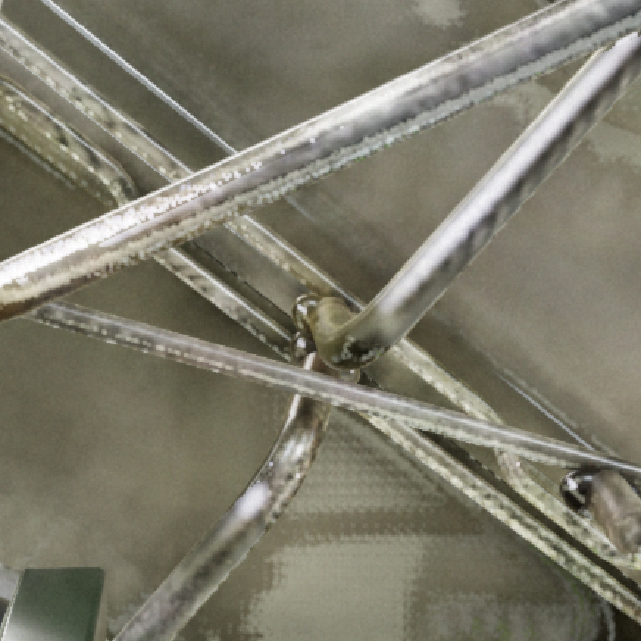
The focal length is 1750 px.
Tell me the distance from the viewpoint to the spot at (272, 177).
212 mm
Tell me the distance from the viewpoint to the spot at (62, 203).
311 mm
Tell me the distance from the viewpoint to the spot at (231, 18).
299 mm
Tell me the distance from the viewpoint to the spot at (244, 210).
214 mm
